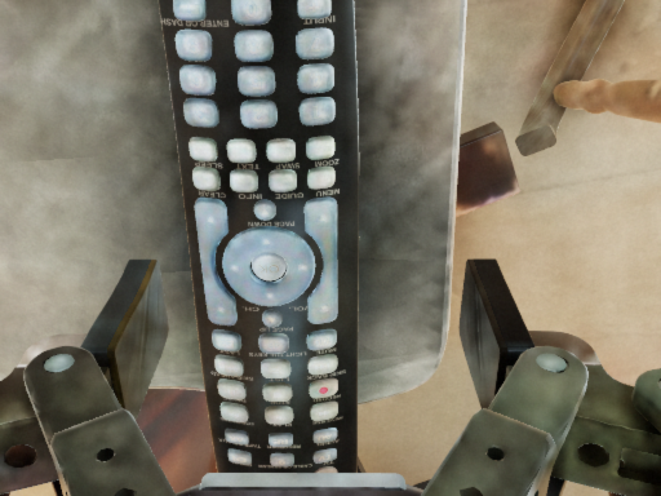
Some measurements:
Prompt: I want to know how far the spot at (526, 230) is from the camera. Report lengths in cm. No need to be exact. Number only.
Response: 84

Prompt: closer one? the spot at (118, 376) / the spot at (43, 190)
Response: spot at (118, 376)

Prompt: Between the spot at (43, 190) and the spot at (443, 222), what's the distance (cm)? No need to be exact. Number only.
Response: 12

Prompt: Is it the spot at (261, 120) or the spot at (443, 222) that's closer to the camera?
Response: spot at (261, 120)

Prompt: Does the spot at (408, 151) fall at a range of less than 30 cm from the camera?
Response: Yep

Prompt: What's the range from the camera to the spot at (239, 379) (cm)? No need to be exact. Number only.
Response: 21

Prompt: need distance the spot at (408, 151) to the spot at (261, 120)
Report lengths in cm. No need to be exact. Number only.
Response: 5

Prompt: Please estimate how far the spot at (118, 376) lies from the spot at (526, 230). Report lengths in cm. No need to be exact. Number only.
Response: 76

